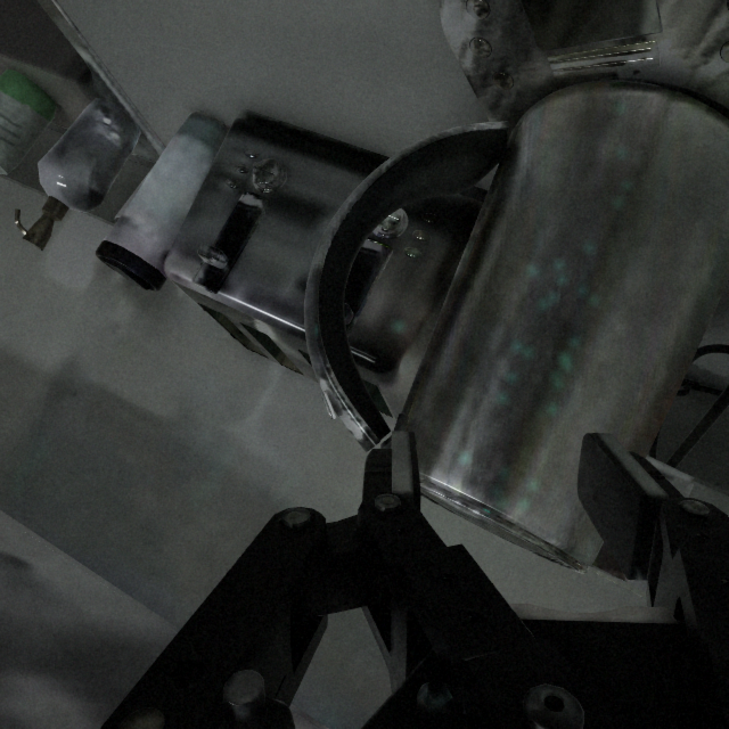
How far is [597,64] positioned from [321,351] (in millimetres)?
201

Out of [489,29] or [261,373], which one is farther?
[261,373]

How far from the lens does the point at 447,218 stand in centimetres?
46.8

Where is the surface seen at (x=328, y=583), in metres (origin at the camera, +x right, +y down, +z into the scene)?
(-0.007, 0.043, 0.111)

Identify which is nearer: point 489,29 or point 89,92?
point 489,29

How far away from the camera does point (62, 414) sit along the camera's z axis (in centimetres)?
74.1

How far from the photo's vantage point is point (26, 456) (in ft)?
2.397

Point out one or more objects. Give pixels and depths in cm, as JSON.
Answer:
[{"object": "black power cable", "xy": [695, 434], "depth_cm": 43.9}, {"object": "metal kettle", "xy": [509, 402], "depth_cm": 25.3}]

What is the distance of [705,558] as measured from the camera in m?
0.094

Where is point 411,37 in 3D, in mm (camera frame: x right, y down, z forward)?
(30, -209, 361)

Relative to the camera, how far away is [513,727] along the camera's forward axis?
6.2 cm

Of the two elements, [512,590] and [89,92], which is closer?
[512,590]

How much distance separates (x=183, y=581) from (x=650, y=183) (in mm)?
615

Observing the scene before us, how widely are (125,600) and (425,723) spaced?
667 millimetres

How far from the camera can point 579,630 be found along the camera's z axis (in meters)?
0.086

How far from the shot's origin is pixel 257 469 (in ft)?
2.215

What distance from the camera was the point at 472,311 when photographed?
0.282 metres

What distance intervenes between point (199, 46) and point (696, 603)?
537mm
